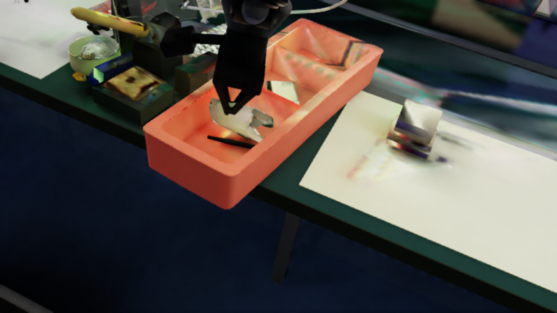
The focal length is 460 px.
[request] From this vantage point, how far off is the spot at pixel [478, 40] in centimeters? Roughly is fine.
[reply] around 118 cm
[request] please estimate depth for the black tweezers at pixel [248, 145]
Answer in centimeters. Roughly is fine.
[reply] around 73 cm
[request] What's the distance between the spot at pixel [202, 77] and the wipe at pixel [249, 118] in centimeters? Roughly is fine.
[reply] around 15 cm
